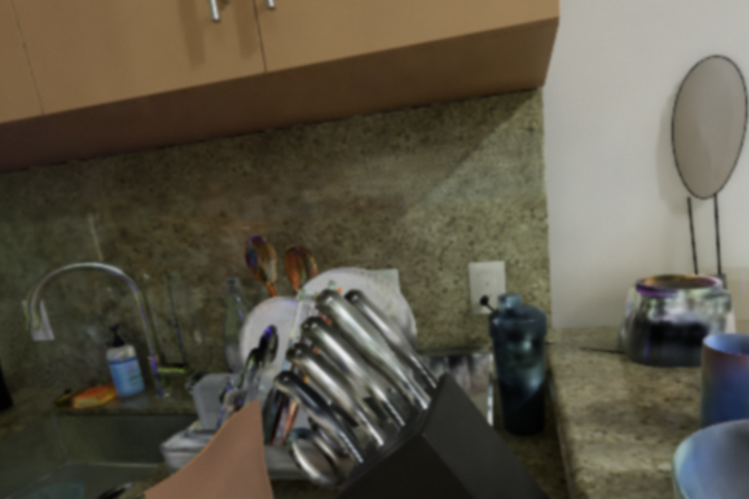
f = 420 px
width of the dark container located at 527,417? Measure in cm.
8.0 centimeters

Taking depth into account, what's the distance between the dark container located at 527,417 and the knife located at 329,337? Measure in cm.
43.1 centimeters

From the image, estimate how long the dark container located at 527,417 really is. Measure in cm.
23.7 centimeters

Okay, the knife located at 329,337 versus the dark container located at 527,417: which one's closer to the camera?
the knife

